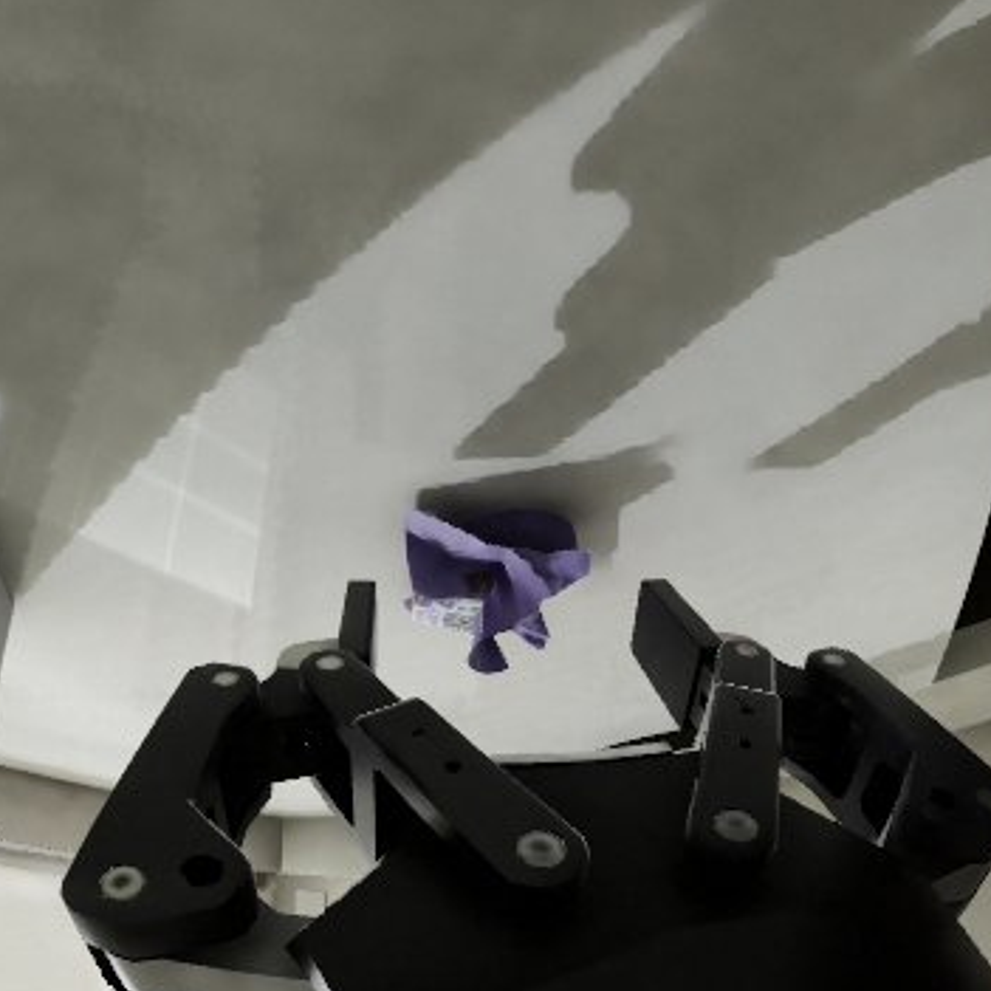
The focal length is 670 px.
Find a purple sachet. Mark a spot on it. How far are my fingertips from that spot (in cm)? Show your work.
Where the fingertips would meet: pixel (505, 604), depth ≈ 17.2 cm
Purple sachet: pixel (487, 591), depth ≈ 17.0 cm
Forward = object depth - fingertip depth = 17.0 - 17.2 = -0.2 cm
Right of the fingertips ≈ -0.5 cm
Down from the fingertips ≈ -0.4 cm
Distance = √(forward² + right² + down²) = √((-0.2)² + (-0.5)² + (-0.4)²) = 0.7 cm
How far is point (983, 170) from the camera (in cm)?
7.4
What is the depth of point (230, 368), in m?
0.122
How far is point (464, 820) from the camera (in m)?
0.075
